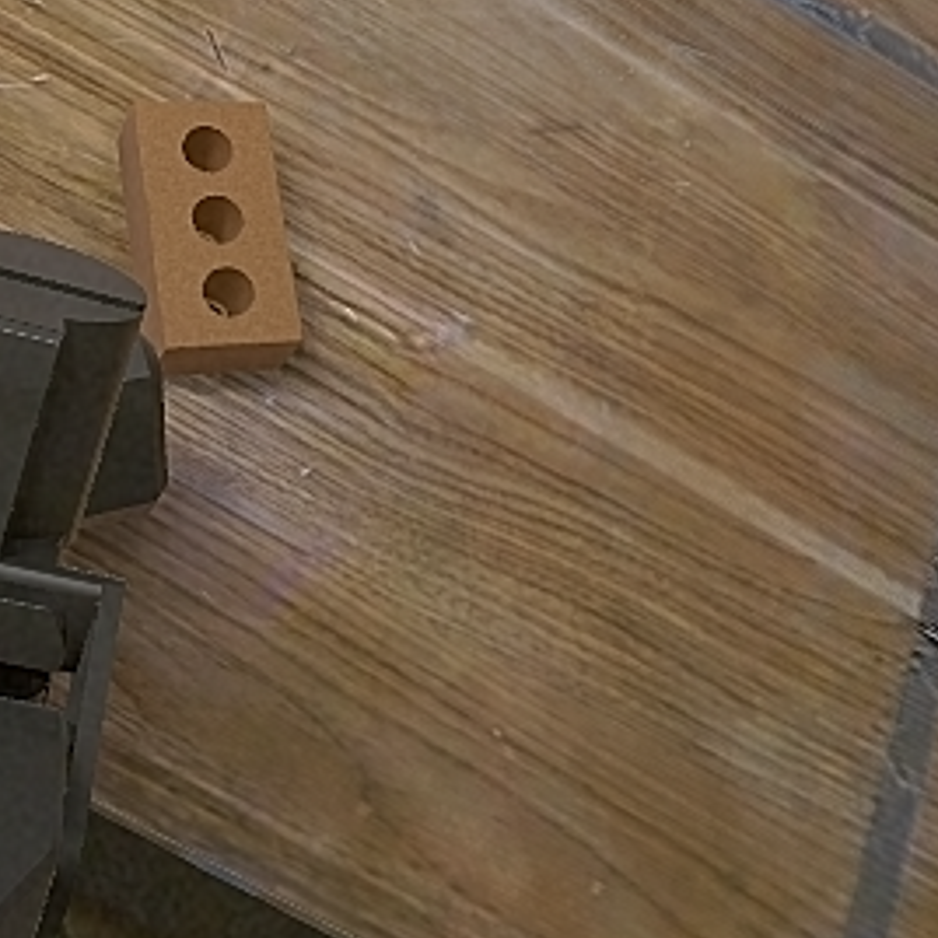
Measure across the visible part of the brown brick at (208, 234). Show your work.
Real size ≈ 10.3 cm
Edge pixels: (190, 101), (227, 370)
Size in the image = √((227 − 190)² + (370 − 101)²) = 272 px
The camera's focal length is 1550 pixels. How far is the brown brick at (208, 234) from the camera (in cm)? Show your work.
Distance = focal length × real size / size in the image = 1550 × 10.3 / 272 = 58.7 cm
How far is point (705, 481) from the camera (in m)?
0.64
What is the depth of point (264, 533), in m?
0.57
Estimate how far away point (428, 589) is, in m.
0.59
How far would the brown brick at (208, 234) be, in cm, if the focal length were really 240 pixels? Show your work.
Distance = focal length × real size / size in the image = 240 × 10.3 / 272 = 9.1 cm
